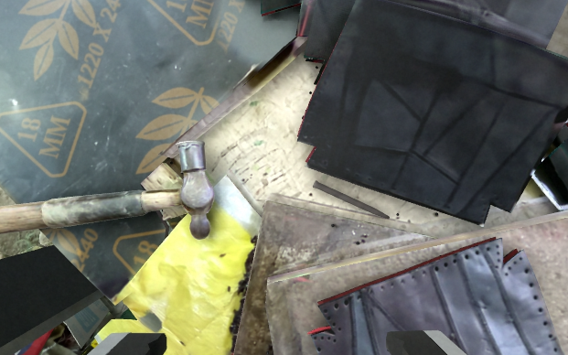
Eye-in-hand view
Operator: The surface at (519, 127): less than 50 cm from camera? True or false?
Robot: true
Operator: is the camera less than 20 cm away from the hammer at (54, 210)
True or false?
Robot: false
Operator: Guess how far the surface at (83, 353) is from the lens.
Robot: 50.5 cm
Operator: Determine whether the dark metal punch at (380, 214) is located at a distance greater than 73 cm from the camera. True or false?
Robot: false
